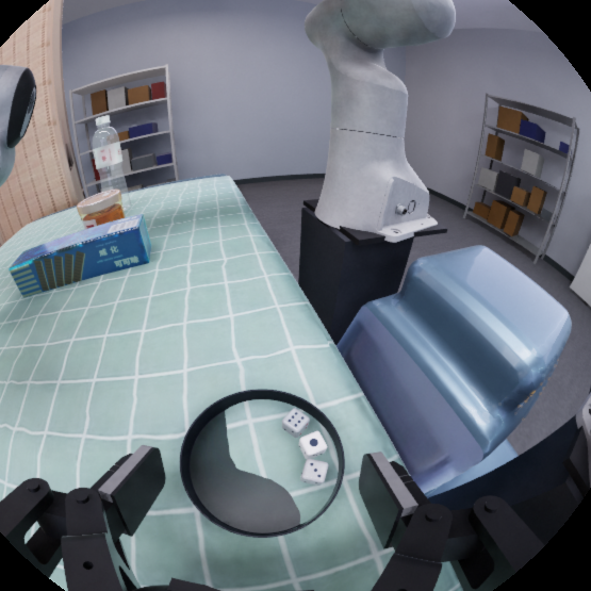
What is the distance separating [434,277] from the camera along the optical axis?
0.266 metres

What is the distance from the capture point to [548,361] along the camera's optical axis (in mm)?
160

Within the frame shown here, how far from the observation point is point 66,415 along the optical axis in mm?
113

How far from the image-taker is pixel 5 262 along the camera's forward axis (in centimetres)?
27.5

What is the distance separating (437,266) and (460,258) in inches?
2.30

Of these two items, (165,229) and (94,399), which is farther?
(165,229)

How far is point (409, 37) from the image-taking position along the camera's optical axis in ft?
0.550

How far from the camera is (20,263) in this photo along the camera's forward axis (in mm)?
179

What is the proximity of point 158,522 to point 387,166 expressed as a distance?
1.332 ft

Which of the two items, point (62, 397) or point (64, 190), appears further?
point (64, 190)

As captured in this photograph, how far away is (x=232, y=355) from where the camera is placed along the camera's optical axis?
17.2 cm

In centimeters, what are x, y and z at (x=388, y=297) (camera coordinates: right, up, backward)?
(13.2, -0.3, -34.7)

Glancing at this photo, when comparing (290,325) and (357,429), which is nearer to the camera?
(357,429)

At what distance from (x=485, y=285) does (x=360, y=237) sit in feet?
0.563

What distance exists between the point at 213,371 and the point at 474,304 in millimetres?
257

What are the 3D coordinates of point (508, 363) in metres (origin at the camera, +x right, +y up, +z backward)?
(0.206, -0.066, -0.180)

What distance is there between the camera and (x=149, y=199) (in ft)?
1.595
